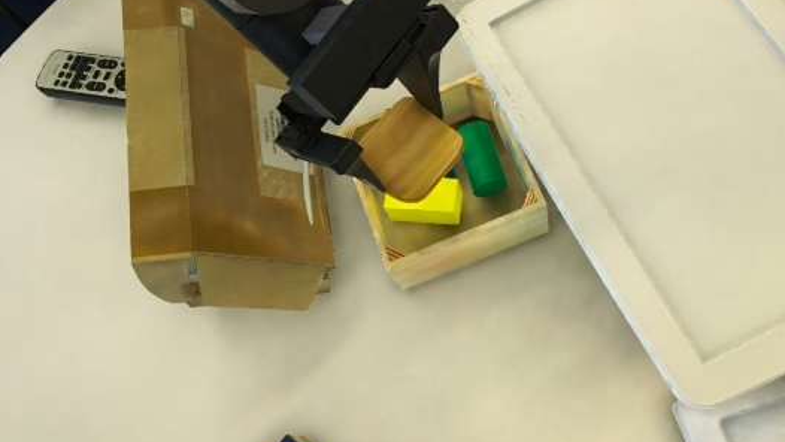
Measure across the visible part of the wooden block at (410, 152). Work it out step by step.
Physical size ~ 6.5 cm
Endpoints: (377, 121), (440, 180)
Size in pixels = sqrt((440 - 377)**2 + (180 - 121)**2) = 86 px
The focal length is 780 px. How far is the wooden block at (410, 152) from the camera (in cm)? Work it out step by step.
Depth = focal length * physical size / size in pixels = 780 * 6.5 / 86 = 59.0 cm
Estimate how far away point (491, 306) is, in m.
0.63
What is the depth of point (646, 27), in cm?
55.5
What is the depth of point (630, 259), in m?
0.50
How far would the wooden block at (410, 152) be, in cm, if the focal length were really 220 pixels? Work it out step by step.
Depth = focal length * physical size / size in pixels = 220 * 6.5 / 86 = 16.6 cm
